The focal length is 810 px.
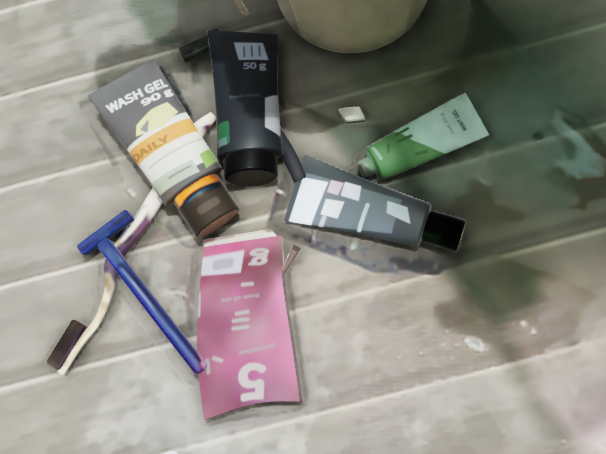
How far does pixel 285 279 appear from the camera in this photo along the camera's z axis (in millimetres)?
508

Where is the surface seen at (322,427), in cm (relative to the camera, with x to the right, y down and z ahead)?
(1.2, 12.1, 48.6)

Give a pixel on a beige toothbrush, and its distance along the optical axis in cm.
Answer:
(68,354), 50.3 cm

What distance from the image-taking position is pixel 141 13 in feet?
1.832

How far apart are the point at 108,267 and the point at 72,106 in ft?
0.388

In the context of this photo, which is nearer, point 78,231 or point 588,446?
point 588,446

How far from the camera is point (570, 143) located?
508 millimetres

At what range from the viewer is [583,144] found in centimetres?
50.7

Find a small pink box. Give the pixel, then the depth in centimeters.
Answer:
(251,350), 48.4 centimeters

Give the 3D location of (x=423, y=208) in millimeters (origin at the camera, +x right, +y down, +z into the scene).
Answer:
(73, -11, 486)

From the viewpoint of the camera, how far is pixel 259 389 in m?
0.478

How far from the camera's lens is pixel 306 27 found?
0.514 m

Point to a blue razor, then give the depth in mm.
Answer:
(132, 283), 498 mm

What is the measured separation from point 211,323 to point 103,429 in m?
0.095

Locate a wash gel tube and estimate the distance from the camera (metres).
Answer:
[152,122], 0.501 metres

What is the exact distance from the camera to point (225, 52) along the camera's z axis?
1.728ft

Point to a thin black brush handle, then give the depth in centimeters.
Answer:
(289,153), 51.7 centimeters

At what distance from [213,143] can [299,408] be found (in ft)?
0.591

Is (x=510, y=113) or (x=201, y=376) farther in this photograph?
(x=510, y=113)

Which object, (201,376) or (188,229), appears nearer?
(201,376)

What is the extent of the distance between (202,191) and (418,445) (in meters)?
0.199

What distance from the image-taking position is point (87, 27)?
560mm
